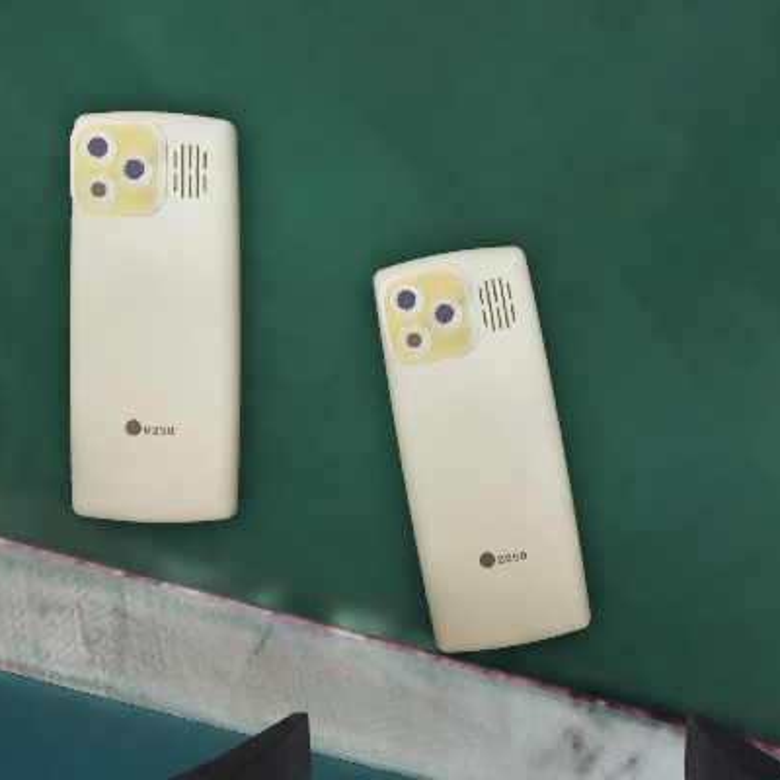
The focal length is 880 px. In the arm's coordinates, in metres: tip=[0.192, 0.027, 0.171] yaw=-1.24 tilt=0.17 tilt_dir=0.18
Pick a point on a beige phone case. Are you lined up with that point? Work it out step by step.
Beige phone case: pixel (486, 535)
Going straight down, the gripper lands at: (493, 569)
Offset right in the picture ≈ -0.002 m
Offset up in the picture ≈ 0.011 m
Picture right, in the arm's axes = (cos(yaw), sin(yaw)) = (cos(-1.24), sin(-1.24)) = (0.325, -0.946)
Picture up, in the arm's axes = (-sin(yaw), cos(yaw)) = (0.946, 0.325)
Move = offset right × picture right + offset up × picture up = -0.002 × (0.325, -0.946) + 0.011 × (0.946, 0.325) = (0.010, 0.005) m
Target = tip + move = (0.192, 0.027) + (0.010, 0.005) = (0.202, 0.032) m
Length of the move = √(0.010² + 0.005²) = 0.011 m
Lined up (within 0.02 m)? 0.011 < 0.02, so yes
